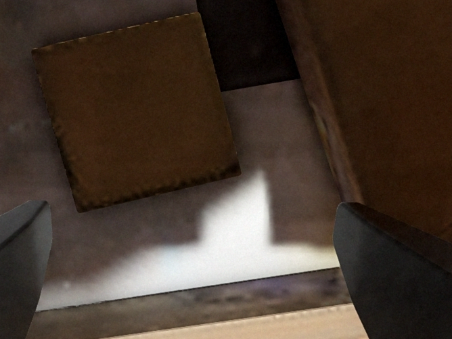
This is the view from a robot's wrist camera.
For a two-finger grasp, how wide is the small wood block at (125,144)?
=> 4.5 cm
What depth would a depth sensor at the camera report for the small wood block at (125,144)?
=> 12.9 cm
